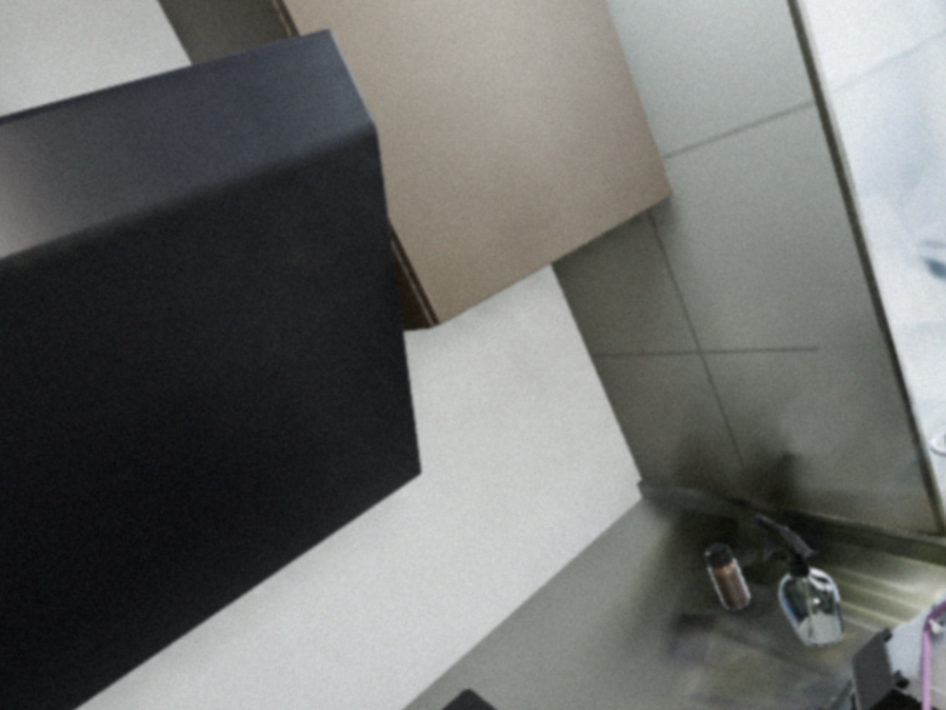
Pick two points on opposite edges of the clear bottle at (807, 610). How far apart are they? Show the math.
True size ≈ 6.5 cm
Edge pixels: (786, 615), (839, 603)
Size in pixels = √((839 - 786)² + (615 - 603)²) = 54 px
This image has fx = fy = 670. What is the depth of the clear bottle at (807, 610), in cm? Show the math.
Distance from the camera = focal length · true size / size in pixels = 670 · 6.5 / 54 = 80.6 cm
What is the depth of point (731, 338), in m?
0.998
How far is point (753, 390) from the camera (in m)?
1.016
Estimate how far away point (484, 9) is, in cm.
76.0
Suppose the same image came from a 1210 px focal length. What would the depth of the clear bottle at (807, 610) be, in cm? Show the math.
Distance from the camera = focal length · true size / size in pixels = 1210 · 6.5 / 54 = 145.6 cm
